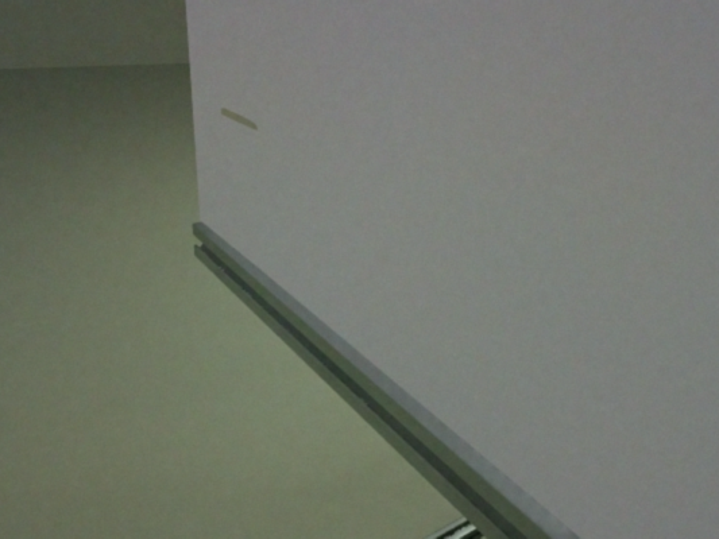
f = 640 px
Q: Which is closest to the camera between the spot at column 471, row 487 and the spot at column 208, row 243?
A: spot at column 471, row 487
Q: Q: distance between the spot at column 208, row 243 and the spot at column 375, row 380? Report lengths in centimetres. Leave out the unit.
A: 22.9
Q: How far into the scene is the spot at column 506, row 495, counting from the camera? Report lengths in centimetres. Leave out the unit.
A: 27.0
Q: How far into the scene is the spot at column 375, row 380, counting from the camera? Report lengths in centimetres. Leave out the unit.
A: 34.3
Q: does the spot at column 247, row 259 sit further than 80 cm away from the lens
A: Nope
